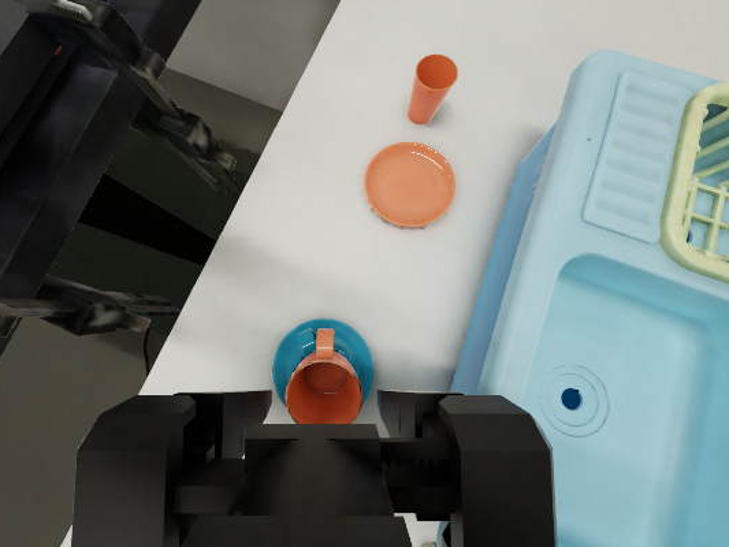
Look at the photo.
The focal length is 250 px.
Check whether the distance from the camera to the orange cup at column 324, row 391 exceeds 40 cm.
Nope
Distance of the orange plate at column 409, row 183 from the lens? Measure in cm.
29.1 cm
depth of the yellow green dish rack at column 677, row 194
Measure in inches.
7.7 in
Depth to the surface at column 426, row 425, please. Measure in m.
0.124 m
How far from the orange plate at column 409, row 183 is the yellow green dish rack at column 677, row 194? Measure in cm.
19.0 cm
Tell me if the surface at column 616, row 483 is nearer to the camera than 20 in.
Yep
